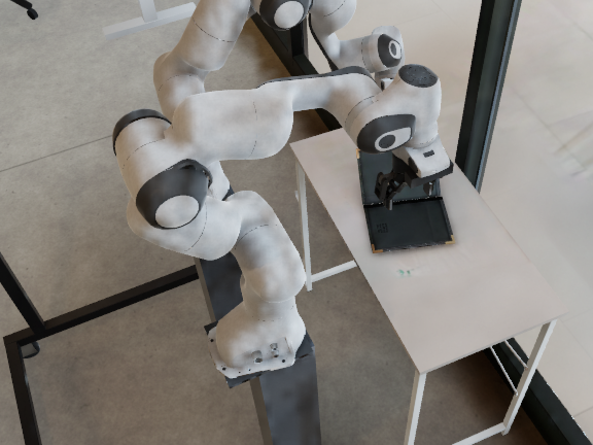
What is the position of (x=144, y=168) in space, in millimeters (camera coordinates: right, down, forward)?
(-225, -80, 1060)

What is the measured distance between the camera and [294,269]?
4.258 ft

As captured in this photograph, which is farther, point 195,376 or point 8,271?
point 195,376

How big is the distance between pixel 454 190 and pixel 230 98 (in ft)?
3.31

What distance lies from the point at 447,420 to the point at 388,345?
32.7cm

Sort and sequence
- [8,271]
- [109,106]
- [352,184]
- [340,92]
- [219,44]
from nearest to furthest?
1. [340,92]
2. [219,44]
3. [352,184]
4. [8,271]
5. [109,106]

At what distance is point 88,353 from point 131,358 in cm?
15.9

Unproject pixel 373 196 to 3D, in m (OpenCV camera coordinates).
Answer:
(0.206, -0.071, 1.902)

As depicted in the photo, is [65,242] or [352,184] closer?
[352,184]

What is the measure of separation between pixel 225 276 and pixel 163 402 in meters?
0.55

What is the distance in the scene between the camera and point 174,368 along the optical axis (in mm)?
2464

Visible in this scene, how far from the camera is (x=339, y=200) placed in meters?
1.93

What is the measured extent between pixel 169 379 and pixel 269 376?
907 mm

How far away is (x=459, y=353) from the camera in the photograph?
1.62 meters

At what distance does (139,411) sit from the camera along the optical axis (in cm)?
237.0

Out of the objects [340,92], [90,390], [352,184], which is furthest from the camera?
[90,390]

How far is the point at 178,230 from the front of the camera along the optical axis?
1176 mm

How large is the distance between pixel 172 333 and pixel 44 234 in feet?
2.43

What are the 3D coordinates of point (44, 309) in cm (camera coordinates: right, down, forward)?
(-93.0, 32.1, 264.9)

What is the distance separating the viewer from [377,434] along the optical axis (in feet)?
7.45

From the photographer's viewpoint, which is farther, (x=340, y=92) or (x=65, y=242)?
(x=65, y=242)

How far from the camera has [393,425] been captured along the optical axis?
2.29 meters

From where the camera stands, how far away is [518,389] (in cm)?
201.3
